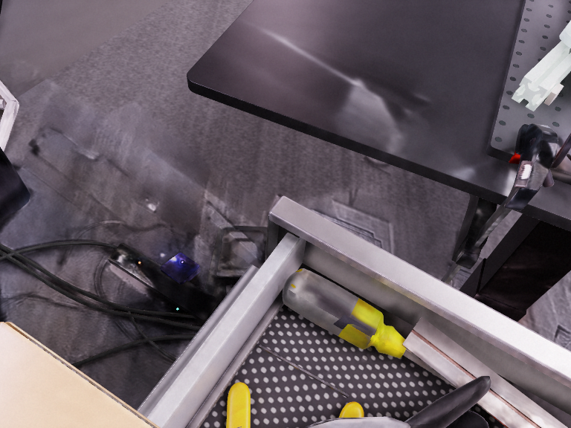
Pixel (422, 186) and pixel (471, 36): which one is nearer to the camera?
Answer: It's pixel (471, 36).
How far is pixel (294, 196) located from pixel (227, 401)?
Answer: That's roughly 1.06 m.
How far does pixel (91, 171) lie from the point of view of this shot?
Answer: About 1.35 m.
How much further from the camera does pixel (178, 150) appear to be than pixel (59, 270)?
Answer: Around 0.24 m deeper.
How far off is pixel (294, 196) from whoever took this picture?
Answer: That's 1.34 m.
For this image, determine the depth of pixel (227, 401).
Answer: 0.29 m, roughly.
